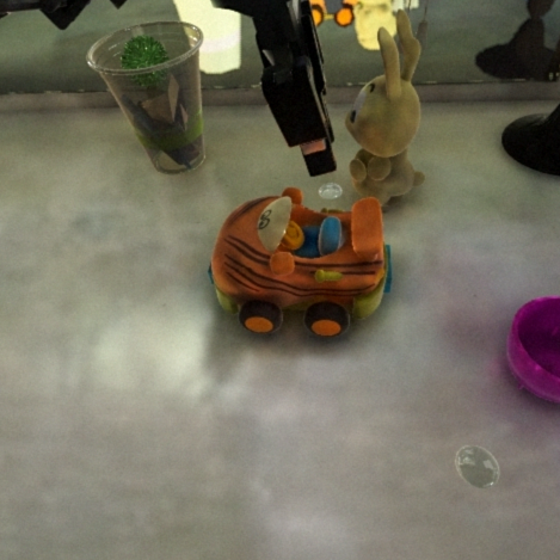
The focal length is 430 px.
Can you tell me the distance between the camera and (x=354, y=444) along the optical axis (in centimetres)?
24.3

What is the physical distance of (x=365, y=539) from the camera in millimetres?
214

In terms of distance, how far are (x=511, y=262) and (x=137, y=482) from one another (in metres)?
0.291

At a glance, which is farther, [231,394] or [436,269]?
[436,269]

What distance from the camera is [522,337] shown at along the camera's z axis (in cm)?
27.4

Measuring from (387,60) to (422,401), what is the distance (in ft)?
0.689

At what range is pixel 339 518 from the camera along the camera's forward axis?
0.220 meters

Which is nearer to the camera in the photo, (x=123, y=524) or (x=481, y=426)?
(x=123, y=524)

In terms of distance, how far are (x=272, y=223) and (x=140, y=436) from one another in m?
0.152

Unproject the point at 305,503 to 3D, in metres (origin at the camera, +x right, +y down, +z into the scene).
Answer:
(0.013, 0.118, 0.225)

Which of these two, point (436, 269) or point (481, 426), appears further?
point (436, 269)

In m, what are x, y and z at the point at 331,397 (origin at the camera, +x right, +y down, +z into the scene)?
(0.031, 0.072, 0.262)

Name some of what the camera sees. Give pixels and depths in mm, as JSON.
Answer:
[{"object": "yellow bunny toy", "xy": [388, 99], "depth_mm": 292}, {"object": "clear plastic cup", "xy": [157, 117], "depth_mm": 358}, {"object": "orange tiger toy car", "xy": [266, 276], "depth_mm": 260}, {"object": "clear glass gem", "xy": [486, 475], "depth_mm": 222}]

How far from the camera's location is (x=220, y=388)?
0.886 feet

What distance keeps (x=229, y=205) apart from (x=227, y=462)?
221 millimetres

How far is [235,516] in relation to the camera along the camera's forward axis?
0.223 metres

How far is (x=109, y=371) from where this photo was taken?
283mm

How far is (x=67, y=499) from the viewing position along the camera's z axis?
0.233m
